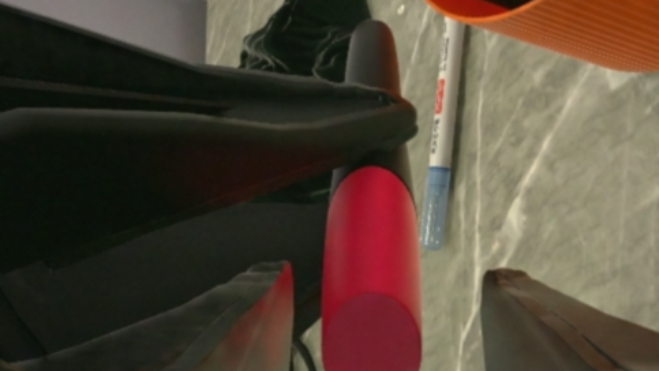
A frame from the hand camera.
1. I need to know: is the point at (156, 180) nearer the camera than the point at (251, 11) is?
yes
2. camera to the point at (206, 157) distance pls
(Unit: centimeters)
about 12.2 cm
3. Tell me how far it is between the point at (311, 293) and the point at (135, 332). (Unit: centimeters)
about 7.2 cm
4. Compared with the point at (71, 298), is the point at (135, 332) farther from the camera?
no
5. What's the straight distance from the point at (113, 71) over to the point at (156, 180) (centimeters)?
about 4.6 cm
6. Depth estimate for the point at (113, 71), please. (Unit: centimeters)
about 15.6 cm
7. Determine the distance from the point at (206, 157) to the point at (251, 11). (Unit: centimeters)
about 62.3 cm
